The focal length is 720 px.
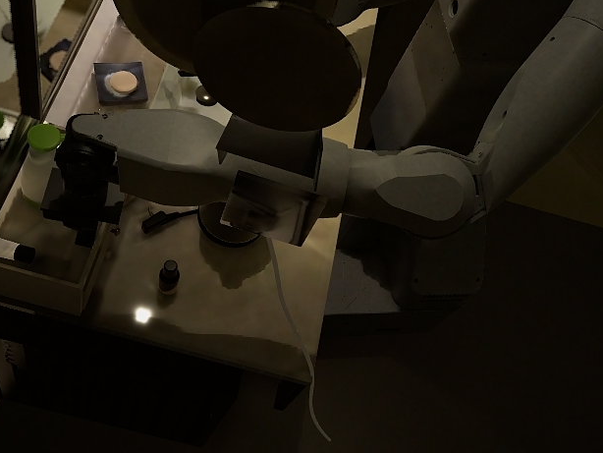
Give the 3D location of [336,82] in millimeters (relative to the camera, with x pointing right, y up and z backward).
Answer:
(28, 116, -573)

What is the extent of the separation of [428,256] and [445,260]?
1.96 inches

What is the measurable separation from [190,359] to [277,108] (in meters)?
0.83

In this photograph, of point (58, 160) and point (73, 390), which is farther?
point (73, 390)

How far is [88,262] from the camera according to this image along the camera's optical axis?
3.460ft

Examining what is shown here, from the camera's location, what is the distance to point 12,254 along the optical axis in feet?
3.35

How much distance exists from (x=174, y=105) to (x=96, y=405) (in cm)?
65.7

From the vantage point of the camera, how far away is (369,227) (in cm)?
187.0

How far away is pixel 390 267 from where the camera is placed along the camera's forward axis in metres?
1.95

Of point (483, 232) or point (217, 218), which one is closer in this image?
point (217, 218)

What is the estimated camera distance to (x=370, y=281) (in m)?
1.95

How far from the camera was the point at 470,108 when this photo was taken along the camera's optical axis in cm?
137.7

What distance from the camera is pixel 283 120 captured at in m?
0.63

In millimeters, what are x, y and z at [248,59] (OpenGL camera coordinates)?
(-42, 134, -572)

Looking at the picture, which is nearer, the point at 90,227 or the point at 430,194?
the point at 430,194

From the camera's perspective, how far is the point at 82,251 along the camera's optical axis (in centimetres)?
107.1

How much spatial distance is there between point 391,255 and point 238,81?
139.3 centimetres
